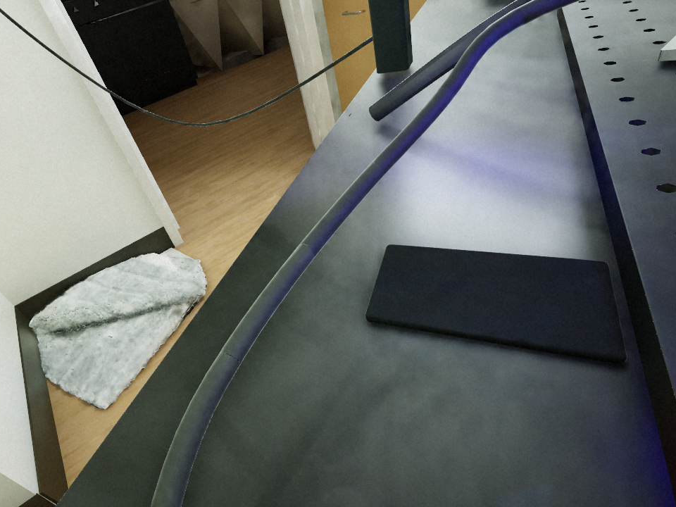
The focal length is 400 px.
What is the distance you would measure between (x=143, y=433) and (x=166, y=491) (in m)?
0.053

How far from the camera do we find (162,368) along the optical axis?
0.434 feet

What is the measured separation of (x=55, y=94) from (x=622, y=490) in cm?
150.6

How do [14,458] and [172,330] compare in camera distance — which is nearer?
[14,458]

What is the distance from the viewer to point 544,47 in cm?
30.8

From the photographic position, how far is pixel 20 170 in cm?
115.8

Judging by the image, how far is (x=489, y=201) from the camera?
0.568ft

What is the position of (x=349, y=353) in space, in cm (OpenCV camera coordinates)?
(0.3, 3.1, 12.5)

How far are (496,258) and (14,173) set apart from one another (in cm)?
148.6

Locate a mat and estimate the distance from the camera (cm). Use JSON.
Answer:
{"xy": [94, 335], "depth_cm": 124.5}

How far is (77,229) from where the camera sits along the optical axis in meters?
1.330

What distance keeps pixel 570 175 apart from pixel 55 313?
1503mm

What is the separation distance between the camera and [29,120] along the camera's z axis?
1129 millimetres

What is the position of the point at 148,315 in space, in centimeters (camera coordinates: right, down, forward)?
(-63.2, 20.8, 127.2)

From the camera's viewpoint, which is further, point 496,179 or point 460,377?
point 496,179

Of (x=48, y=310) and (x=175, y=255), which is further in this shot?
(x=175, y=255)

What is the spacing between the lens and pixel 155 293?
50.29 inches

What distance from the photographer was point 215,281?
53.91 inches

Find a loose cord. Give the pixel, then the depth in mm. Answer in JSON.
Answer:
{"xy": [173, 477], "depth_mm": 71}
